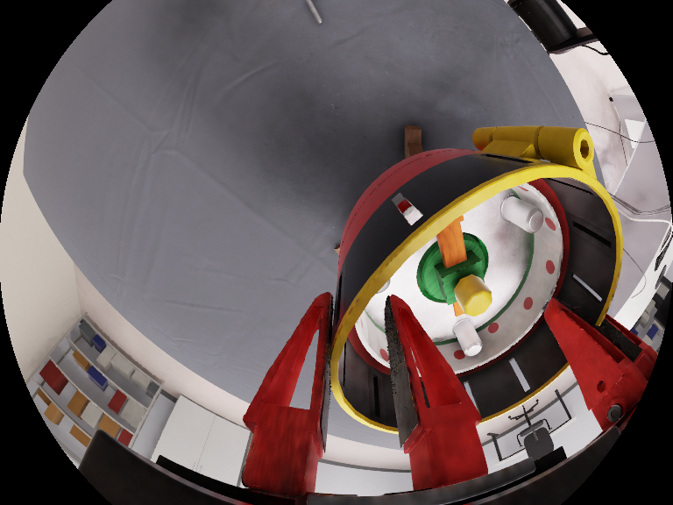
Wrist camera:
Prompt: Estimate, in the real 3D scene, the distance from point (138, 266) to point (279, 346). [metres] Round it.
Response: About 0.29 metres.

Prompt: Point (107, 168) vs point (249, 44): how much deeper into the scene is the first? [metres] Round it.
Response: Roughly 0.06 metres.

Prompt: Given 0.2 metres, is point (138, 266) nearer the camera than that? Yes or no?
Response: no

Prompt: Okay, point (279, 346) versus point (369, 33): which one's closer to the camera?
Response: I'd say point (369, 33).

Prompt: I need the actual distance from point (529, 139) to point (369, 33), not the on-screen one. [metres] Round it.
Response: About 0.22 metres.

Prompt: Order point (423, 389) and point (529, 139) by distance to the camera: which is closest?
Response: Point (529, 139) is in front.

